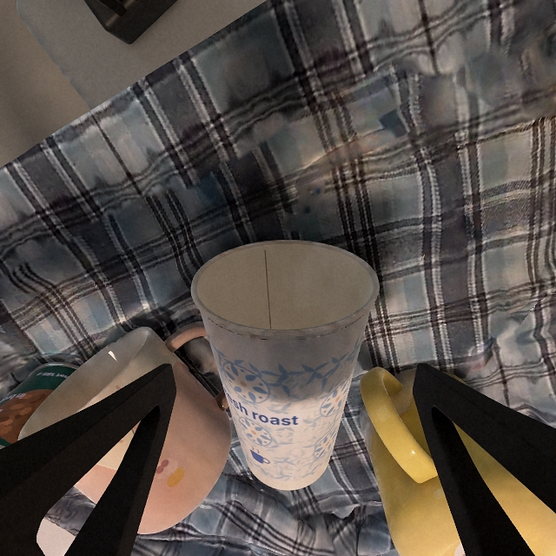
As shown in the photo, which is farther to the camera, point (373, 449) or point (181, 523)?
point (181, 523)

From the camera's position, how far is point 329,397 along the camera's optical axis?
0.146 meters

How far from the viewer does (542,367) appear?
0.215 meters

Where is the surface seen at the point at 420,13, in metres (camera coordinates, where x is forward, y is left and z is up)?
(0.142, -0.065, 0.121)

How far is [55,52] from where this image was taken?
0.617 m

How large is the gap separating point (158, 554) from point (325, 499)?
0.159 meters

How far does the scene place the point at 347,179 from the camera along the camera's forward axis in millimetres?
176

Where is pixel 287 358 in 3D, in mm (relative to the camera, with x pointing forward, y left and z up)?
(122, -4, -31)

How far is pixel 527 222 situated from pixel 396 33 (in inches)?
4.97

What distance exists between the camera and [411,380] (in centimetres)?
21.5

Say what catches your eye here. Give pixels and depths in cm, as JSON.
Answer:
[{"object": "white paper cup", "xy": [275, 307], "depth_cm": 20.5}]

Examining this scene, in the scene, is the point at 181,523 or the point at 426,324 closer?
the point at 426,324

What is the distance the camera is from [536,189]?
0.568 ft

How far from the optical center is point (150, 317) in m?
0.211

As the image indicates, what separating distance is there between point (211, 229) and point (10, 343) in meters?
0.178

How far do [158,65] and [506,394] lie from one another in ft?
2.480

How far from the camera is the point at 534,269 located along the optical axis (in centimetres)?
19.0

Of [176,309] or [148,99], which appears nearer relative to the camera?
[148,99]
